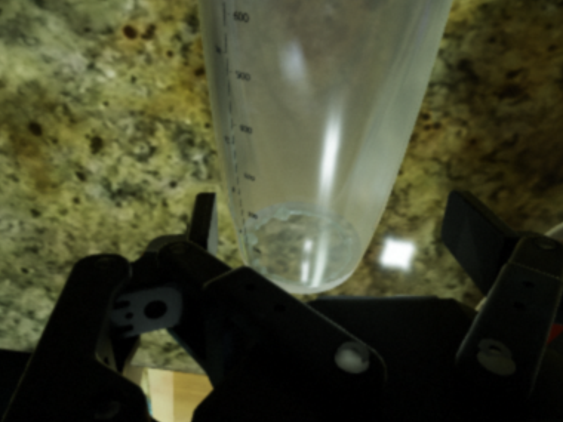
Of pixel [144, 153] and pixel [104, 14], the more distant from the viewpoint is pixel [144, 153].
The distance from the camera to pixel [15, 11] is 20.6 centimetres.
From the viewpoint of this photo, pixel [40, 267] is 31.3 centimetres away.
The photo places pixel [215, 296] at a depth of 9.4 centimetres.
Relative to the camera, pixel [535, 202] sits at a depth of 26.8 centimetres.
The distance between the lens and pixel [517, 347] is 8.1 centimetres.
